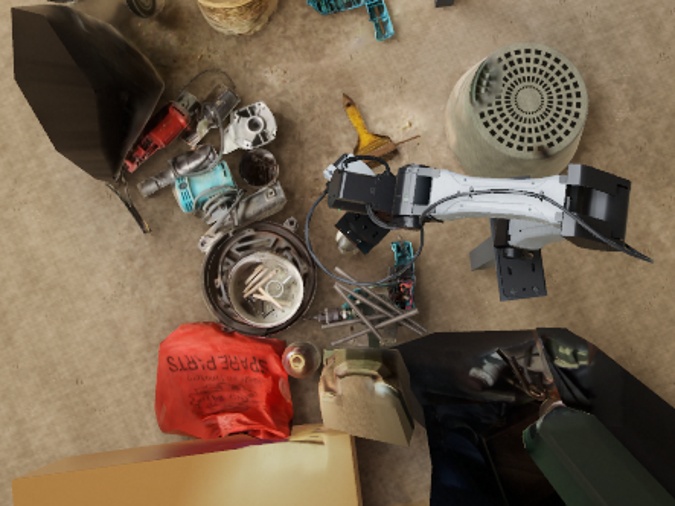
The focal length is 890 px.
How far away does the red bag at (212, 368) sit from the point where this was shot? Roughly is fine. Maybe 1.9 m.
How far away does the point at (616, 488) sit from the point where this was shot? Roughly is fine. Maybe 1.7 m.
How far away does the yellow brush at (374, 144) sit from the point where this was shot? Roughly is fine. Maybe 2.0 m.
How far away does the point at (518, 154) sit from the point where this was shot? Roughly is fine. Maybe 1.8 m.
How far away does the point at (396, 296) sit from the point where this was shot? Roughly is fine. Maybe 2.0 m.
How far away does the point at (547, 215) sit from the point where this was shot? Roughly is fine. Maybe 1.1 m.
